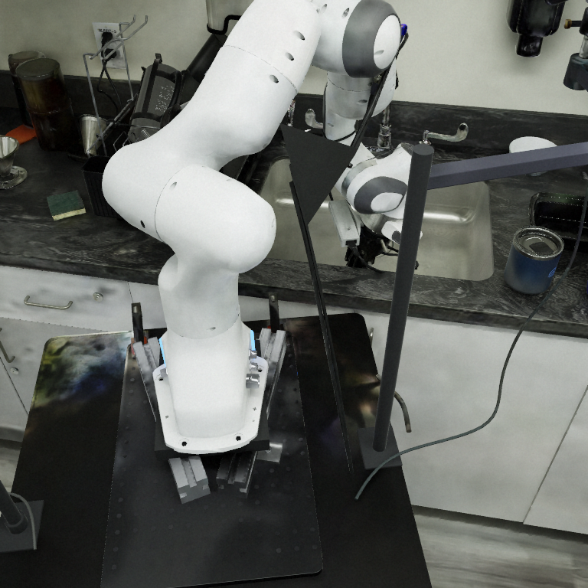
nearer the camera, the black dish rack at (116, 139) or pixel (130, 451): pixel (130, 451)
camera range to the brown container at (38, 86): 1.54m
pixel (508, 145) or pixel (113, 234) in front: pixel (113, 234)
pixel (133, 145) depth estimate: 0.84m
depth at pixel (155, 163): 0.80m
